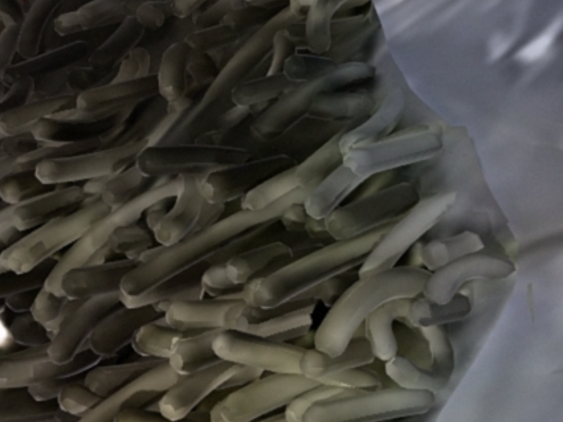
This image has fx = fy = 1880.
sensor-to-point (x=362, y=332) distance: 10.5 in.
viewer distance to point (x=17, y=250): 11.0 in.
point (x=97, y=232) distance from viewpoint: 11.4 in.
